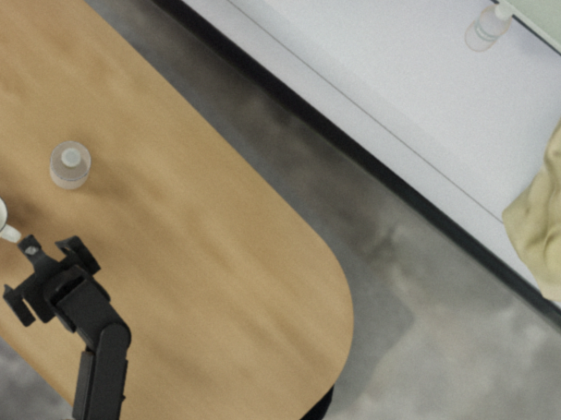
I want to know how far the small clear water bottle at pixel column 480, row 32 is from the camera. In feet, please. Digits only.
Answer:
9.1
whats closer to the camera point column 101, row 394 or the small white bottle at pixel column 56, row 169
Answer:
point column 101, row 394
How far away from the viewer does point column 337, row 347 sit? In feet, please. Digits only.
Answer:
8.7
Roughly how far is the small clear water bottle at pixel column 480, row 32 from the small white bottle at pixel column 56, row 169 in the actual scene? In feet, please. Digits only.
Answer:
2.7
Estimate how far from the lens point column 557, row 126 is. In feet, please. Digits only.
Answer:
8.8
